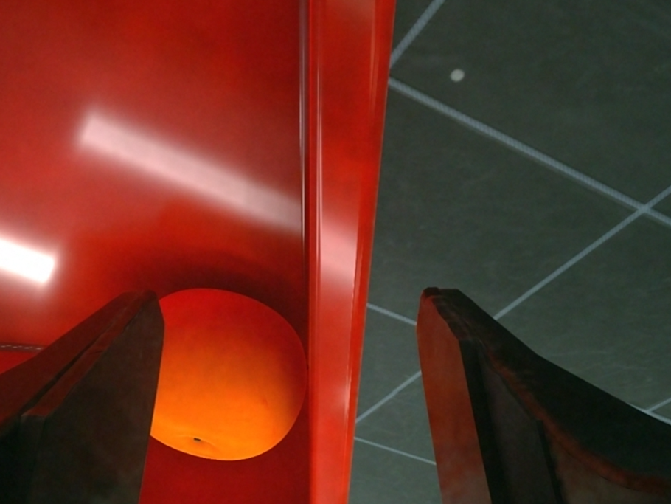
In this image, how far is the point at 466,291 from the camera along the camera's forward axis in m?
0.333

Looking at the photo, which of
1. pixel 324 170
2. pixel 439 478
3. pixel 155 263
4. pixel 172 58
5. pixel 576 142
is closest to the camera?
pixel 439 478

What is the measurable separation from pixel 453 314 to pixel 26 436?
0.217 feet

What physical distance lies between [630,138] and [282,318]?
14.1 centimetres

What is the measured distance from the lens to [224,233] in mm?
302

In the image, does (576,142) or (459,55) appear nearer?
(459,55)

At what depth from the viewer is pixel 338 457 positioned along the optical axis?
0.275 m

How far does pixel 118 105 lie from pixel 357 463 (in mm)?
281

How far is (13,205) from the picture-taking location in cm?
29.6

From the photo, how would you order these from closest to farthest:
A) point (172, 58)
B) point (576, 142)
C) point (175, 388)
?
point (172, 58) < point (576, 142) < point (175, 388)

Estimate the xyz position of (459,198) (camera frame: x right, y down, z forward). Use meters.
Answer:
(0.044, -0.019, 0.289)

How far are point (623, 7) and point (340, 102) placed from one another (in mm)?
113

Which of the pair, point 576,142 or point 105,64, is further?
point 576,142

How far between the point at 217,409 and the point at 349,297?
10.7cm

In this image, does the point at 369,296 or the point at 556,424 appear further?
the point at 369,296

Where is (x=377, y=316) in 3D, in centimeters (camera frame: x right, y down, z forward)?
(1.8, 2.8, 35.1)

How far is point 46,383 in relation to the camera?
0.316 ft

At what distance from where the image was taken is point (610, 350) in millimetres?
360

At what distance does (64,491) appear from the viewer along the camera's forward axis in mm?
94

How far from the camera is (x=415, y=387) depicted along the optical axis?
1.299ft

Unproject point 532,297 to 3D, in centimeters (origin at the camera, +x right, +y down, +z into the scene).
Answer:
(8.0, 1.9, 33.3)

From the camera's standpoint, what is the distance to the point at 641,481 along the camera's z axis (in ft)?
0.209

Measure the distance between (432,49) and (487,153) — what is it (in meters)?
0.047
